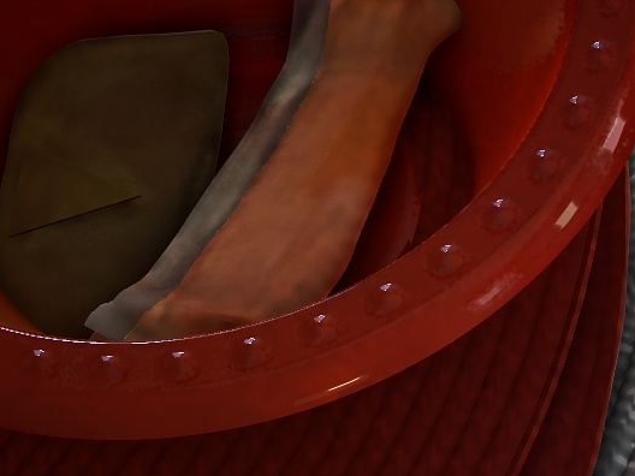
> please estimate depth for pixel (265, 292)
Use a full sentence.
Along the camera's viewing axis, pixel (265, 292) is 0.555m out.
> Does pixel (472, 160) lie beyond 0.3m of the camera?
Yes
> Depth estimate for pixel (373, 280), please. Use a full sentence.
In camera coordinates, pixel (373, 280) has a depth of 0.505m.
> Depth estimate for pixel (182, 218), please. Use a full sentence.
Looking through the camera, pixel (182, 218) is about 0.574m away.
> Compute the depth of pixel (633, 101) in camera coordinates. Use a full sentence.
The camera sees pixel (633, 101) at a depth of 0.518m.
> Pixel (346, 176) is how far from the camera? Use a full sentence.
The z-distance from the camera to pixel (346, 176) is 0.568m.
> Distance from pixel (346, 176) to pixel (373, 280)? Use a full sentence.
Pixel (373, 280) and pixel (346, 176) sit about 0.065m from each other.
